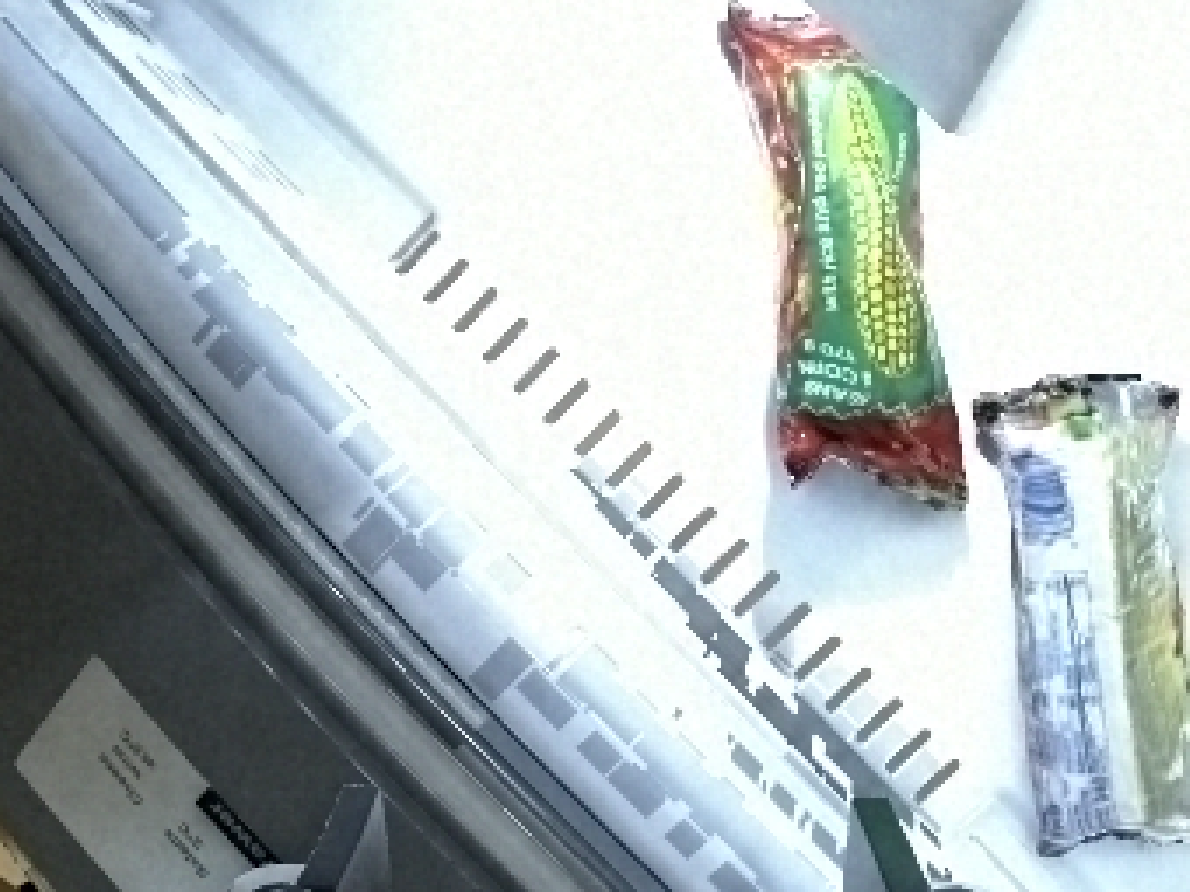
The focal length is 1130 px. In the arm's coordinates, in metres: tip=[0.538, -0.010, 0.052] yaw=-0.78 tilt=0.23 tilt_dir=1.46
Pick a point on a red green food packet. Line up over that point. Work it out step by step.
Red green food packet: pixel (859, 215)
Going straight down, the gripper lands at: (665, 712)
Offset right in the image ≈ 0.052 m
Offset up in the image ≈ 0.140 m
Image right, in the arm's axes = (cos(yaw), sin(yaw)) = (cos(-0.78), sin(-0.78)) = (0.711, -0.703)
Image up, in the arm's axes = (-sin(yaw), cos(yaw)) = (0.703, 0.711)
Move = offset right × image right + offset up × image up = 0.052 × (0.711, -0.703) + 0.140 × (0.703, 0.711) = (0.135, 0.063) m
Goal = tip + move = (0.538, -0.010) + (0.135, 0.063) = (0.673, 0.053) m
Distance to move = √(0.135² + 0.063²) = 0.149 m
Lined up before the move (within 0.02 m)? 0.149 ≥ 0.02, so no
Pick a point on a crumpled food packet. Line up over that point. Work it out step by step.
Crumpled food packet: pixel (1132, 638)
Going straight down, the gripper lands at: (665, 712)
Offset right in the image ≈ 0.141 m
Offset up in the image ≈ 0.009 m
Image right, in the arm's axes = (cos(yaw), sin(yaw)) = (cos(-0.78), sin(-0.78)) = (0.711, -0.703)
Image up, in the arm's axes = (-sin(yaw), cos(yaw)) = (0.703, 0.711)
Move = offset right × image right + offset up × image up = 0.141 × (0.711, -0.703) + 0.009 × (0.703, 0.711) = (0.107, -0.093) m
Goal = tip + move = (0.538, -0.010) + (0.107, -0.093) = (0.645, -0.103) m
Distance to move = √(0.107² + (-0.093)²) = 0.142 m
Lined up before the move (within 0.02 m)? 0.142 ≥ 0.02, so no
